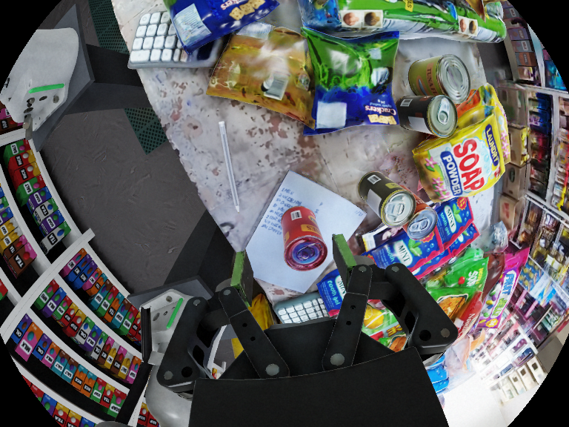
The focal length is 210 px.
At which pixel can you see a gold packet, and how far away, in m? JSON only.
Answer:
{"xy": [267, 72], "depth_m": 0.202}

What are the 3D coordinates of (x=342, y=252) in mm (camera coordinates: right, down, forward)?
(38, 25, 133)

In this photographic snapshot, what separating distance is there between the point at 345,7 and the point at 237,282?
265 mm

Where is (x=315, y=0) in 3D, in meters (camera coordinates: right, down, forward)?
(0.036, -0.246, 0.156)

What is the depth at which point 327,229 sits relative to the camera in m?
0.344

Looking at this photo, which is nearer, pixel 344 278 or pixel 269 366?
pixel 269 366

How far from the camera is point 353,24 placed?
152 mm

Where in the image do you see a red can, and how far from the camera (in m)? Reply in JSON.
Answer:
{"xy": [312, 249], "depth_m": 0.253}

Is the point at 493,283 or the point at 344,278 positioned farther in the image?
the point at 493,283

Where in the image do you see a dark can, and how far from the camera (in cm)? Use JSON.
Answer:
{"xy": [389, 200], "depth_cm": 24.0}

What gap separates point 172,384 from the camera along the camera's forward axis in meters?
0.063

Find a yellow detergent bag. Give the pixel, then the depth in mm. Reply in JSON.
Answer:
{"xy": [475, 150], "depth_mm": 198}

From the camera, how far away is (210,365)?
303 mm

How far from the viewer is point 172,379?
6.5 centimetres

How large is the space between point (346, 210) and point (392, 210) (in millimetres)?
93

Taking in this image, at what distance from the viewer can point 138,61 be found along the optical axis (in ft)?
0.626

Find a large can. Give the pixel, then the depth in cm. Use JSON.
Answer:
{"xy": [450, 78], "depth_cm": 18.0}

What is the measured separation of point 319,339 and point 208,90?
0.907 feet

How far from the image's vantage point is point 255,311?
5.598 feet

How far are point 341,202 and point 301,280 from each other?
0.167m

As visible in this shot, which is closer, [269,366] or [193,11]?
[269,366]

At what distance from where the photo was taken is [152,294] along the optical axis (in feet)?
1.240
